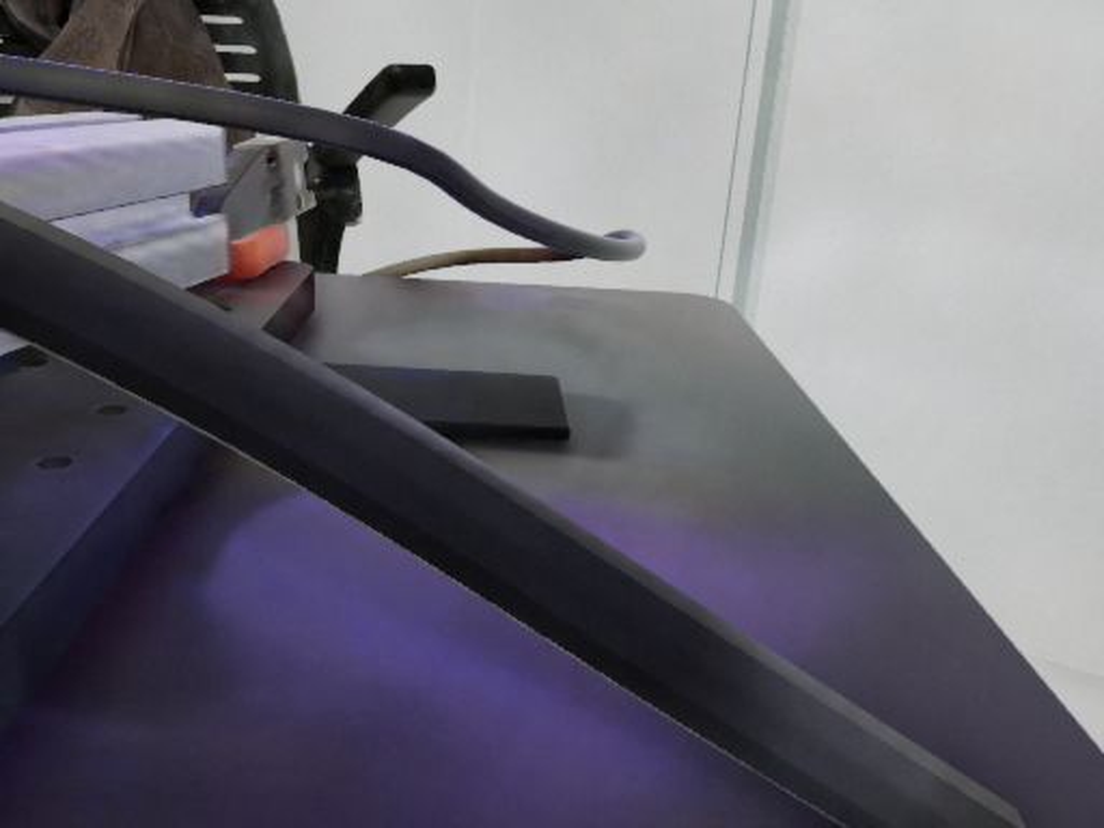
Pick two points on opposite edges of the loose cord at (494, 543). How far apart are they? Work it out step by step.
Physical span ~ 1.1 cm
Edge pixels: (467, 590), (526, 489)
Apparent span = sqrt((526 - 467)**2 + (590 - 489)**2) = 117 px
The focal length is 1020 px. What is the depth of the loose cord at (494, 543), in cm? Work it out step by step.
Distance = focal length * physical span / apparent span = 1020 * 1.1 / 117 = 9.6 cm
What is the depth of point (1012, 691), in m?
0.146
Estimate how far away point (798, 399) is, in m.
0.265
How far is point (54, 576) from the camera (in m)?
0.137
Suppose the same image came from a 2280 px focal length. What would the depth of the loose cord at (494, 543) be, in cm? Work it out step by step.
Distance = focal length * physical span / apparent span = 2280 * 1.1 / 117 = 21.4 cm
